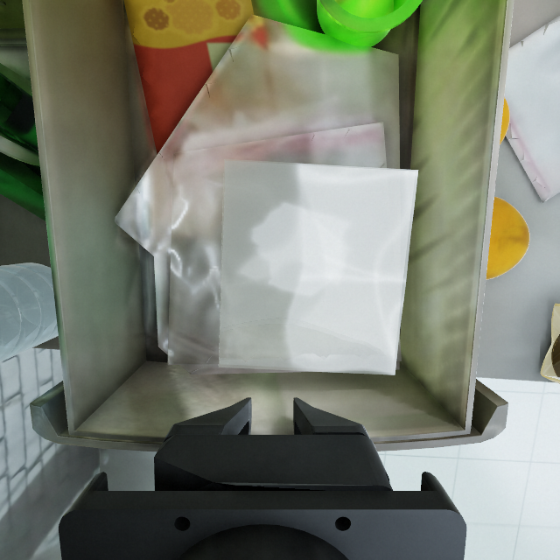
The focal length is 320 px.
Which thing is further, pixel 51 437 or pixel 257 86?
pixel 257 86

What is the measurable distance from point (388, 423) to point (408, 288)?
10.1 centimetres

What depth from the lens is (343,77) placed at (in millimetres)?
211

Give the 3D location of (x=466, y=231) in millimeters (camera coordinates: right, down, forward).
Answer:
(100, -26, 170)

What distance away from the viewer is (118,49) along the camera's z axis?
21.1 centimetres

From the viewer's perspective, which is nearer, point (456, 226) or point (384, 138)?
point (456, 226)

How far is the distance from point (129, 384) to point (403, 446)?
0.586 ft

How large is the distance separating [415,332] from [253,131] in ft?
0.585

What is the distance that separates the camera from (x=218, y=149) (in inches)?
8.02

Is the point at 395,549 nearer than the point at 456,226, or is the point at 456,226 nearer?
the point at 395,549

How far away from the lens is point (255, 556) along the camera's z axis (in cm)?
7.1

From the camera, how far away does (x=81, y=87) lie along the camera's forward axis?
17.5 centimetres

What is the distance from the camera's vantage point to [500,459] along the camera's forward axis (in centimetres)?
123.6

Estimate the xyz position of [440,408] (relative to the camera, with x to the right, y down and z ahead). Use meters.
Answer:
(0.098, 0.078, 0.193)

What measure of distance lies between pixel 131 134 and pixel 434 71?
208 mm

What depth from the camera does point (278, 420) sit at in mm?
189

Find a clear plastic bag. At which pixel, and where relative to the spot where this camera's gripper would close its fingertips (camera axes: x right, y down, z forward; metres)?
(302,262), offset (0.018, -0.085, 0.013)

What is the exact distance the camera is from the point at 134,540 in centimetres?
8.0
